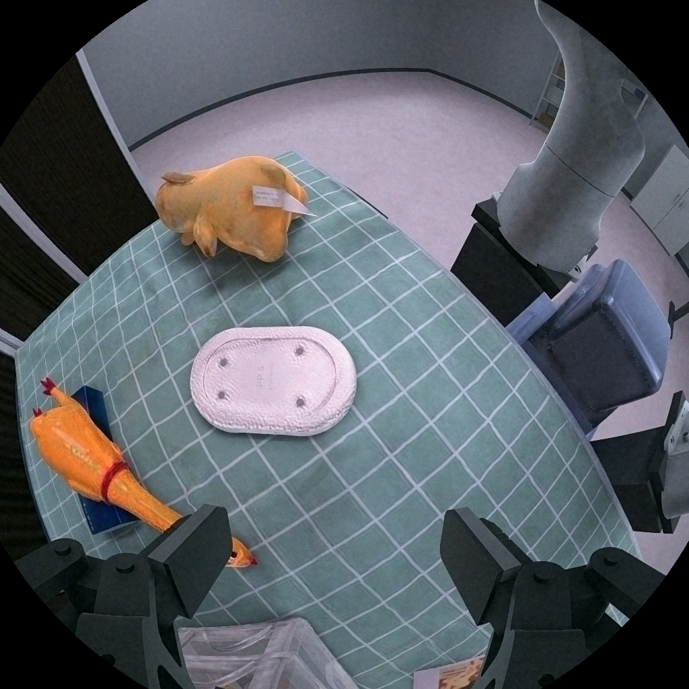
Distance (the yellow-orange animal toy located at (243, 188), the orange rubber chicken located at (86, 456)):
28.8 centimeters
distance from the surface at (149, 190) to the surface at (381, 391):
138.3 centimeters
the surface at (498, 583) ↔ the surface at (244, 631) distance:
28.6 centimeters
distance the surface at (645, 294) to the surface at (144, 546):
83.9 centimeters
the yellow-orange animal toy located at (243, 188) range from camera:
22.1 centimeters
camera range gap the surface at (144, 546) over the surface at (498, 583):
14.3 centimeters
